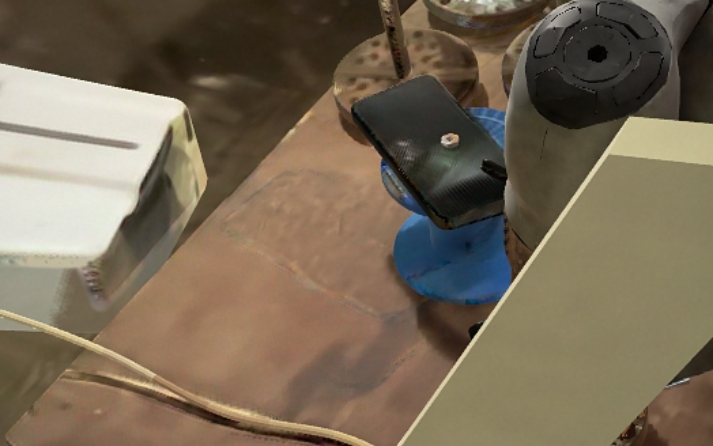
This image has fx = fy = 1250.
the black phone at (415, 161) depth estimate = 1.02 metres
camera range gap the surface at (475, 235) over the surface at (671, 113) = 0.44 metres
more remote of the surface at (389, 78) and the beige cable at (78, 341) = The surface at (389, 78)
the surface at (603, 74) z distance from camera = 0.60 metres
camera depth of the surface at (448, 163) = 1.01 metres
